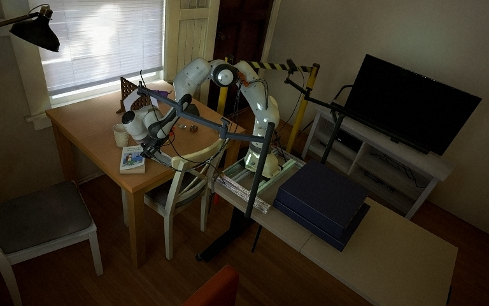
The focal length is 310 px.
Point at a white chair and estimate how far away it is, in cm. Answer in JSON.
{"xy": [28, 220], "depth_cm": 154.5}
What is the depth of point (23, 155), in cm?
198.0
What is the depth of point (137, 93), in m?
1.32
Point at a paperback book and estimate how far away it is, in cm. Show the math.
Pixel: (127, 163)
Edges: (120, 159), (145, 159)
Size in the image = 145 - 120 = 25 px
Physical size ~ 13.5 cm
Depth = focal length * physical size / size in the image = 310 * 13.5 / 25 = 167.4 cm
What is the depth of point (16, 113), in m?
1.82
